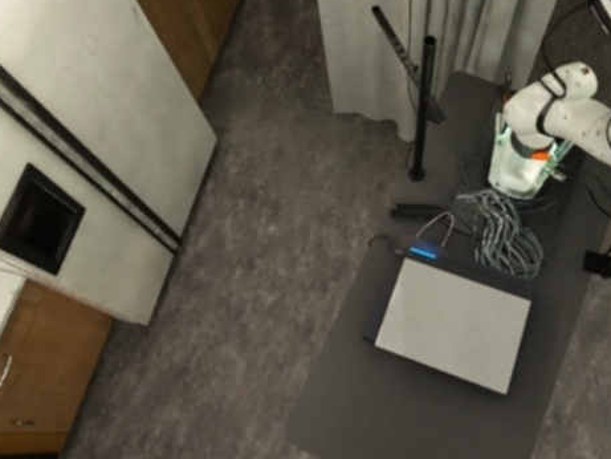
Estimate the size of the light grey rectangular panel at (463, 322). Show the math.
Physical size ≈ 34.0 cm
Edges: (391, 296), (519, 343)
Size in pixels = √((519 - 391)² + (343 - 296)²) = 136 px
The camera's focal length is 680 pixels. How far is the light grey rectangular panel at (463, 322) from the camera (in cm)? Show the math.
Depth = focal length · physical size / size in pixels = 680 · 34.0 / 136 = 170.0 cm
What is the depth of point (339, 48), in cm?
264.2
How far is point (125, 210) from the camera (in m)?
2.303
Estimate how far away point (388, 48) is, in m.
2.584
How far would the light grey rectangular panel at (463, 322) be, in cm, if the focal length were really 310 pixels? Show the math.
Depth = focal length · physical size / size in pixels = 310 · 34.0 / 136 = 77.5 cm
